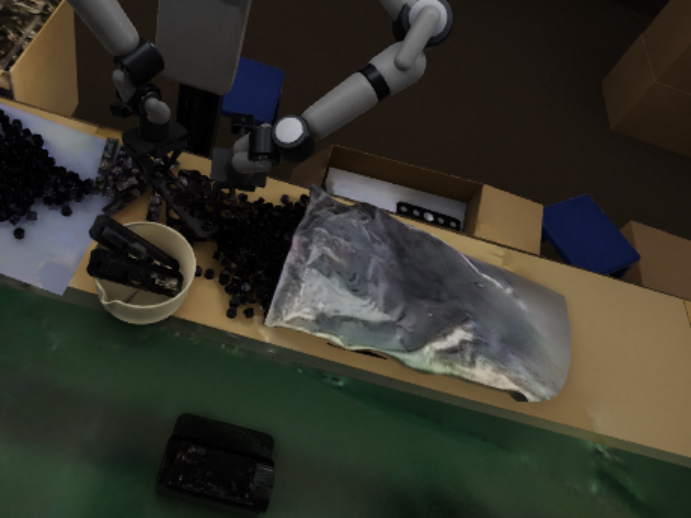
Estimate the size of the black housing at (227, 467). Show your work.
Real size ≈ 17.5 cm
Edges: (164, 451), (274, 479)
Size in the image = √((274 − 164)² + (479 − 451)²) = 114 px
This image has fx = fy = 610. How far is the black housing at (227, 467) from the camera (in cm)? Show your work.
Depth = focal length × real size / size in the image = 610 × 17.5 / 114 = 93.6 cm
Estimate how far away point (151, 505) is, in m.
0.923
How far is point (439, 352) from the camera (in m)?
1.114
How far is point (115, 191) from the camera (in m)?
1.245
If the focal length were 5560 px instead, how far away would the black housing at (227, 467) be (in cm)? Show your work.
Depth = focal length × real size / size in the image = 5560 × 17.5 / 114 = 853.5 cm
